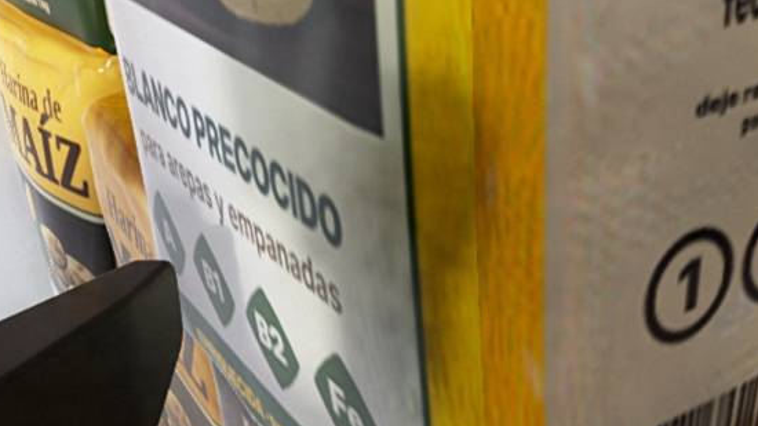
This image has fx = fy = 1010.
wrist cam says up or down from the gripper's centerline for pixel (x=309, y=385)?
For pointing at pixel (x=309, y=385), the required shift in the wrist image is down.
Must the end effector translate rightward to align with pixel (x=309, y=385)?
no
How much approach distance remains between the fingertips and pixel (x=309, y=385)?
The remaining forward travel before the fingers are even with pixel (x=309, y=385) is 1.0 centimeters.
